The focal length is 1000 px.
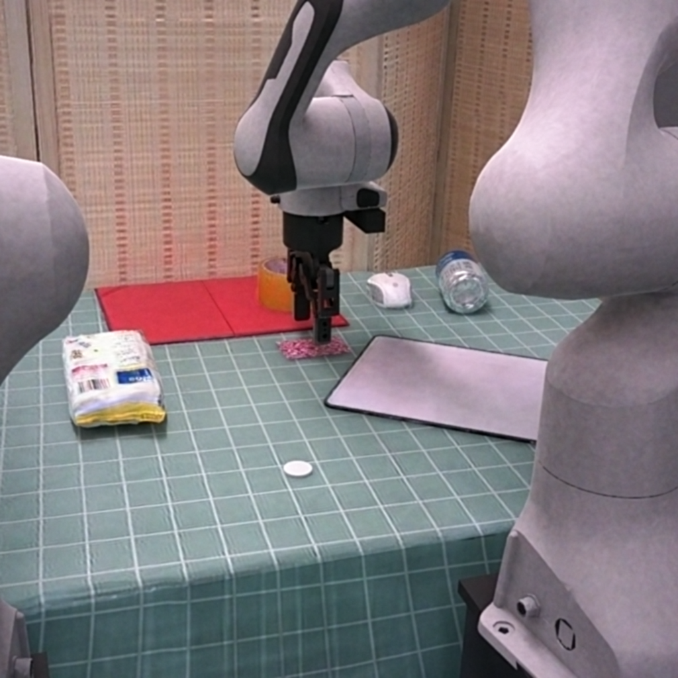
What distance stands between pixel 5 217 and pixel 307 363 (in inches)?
29.97

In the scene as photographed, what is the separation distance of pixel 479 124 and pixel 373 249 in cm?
44.2

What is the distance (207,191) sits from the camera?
58.64 inches

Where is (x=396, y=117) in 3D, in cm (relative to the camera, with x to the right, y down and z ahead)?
(9.6, -36.5, 165.3)

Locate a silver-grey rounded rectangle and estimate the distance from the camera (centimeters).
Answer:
[485,396], 117.2 centimeters

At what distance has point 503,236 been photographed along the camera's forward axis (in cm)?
61.9

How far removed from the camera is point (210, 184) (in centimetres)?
148.6

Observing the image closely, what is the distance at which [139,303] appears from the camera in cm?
141.4

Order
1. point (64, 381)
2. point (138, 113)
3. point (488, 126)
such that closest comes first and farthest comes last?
point (64, 381) → point (138, 113) → point (488, 126)

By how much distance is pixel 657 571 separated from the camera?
69.9 centimetres

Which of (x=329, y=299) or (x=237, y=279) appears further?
(x=237, y=279)

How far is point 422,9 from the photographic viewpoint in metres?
0.932

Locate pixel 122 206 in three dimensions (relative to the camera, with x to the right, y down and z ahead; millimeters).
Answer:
(-315, -193, 1459)

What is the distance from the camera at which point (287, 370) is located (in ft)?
4.041

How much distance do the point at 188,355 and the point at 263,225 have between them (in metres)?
0.344

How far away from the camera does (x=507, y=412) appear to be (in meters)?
1.136

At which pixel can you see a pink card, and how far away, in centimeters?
(306, 349), 128.7 centimeters

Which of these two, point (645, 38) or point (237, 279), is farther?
point (237, 279)

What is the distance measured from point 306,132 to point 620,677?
24.21 inches

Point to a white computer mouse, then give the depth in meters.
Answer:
(379, 287), 1.443 meters
